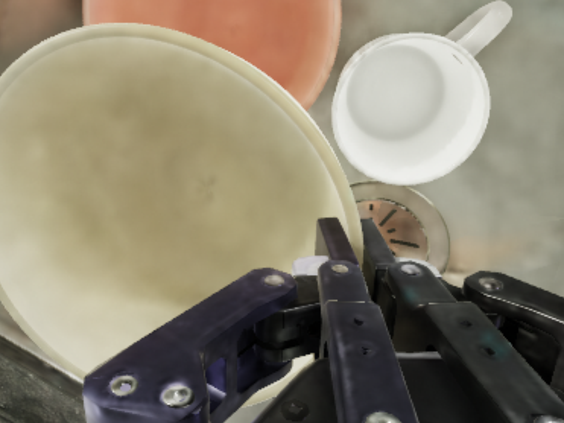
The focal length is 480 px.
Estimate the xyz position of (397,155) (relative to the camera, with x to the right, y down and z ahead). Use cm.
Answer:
(7.2, -3.5, 30.7)

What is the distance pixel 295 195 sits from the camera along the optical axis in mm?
213

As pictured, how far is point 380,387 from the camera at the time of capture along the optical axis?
0.08 meters

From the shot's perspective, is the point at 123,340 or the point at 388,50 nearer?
the point at 123,340

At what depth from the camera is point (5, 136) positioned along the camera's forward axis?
173 mm

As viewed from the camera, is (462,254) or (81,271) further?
(462,254)

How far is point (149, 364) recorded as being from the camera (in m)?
0.09

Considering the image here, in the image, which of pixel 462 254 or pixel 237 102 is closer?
pixel 237 102

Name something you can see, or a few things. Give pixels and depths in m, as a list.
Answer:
- white mug (418, 134): 0.331 m

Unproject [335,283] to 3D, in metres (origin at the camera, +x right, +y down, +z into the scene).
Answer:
(0.013, 0.018, 0.121)

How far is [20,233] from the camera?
0.644 ft

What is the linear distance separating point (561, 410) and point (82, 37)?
150mm

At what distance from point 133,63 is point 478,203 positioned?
274 mm

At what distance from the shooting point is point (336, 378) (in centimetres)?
8.4

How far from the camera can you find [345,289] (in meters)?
0.12

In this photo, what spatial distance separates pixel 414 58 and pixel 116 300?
241mm

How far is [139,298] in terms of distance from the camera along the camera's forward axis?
23.0 cm

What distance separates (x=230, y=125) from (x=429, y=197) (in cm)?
20.3
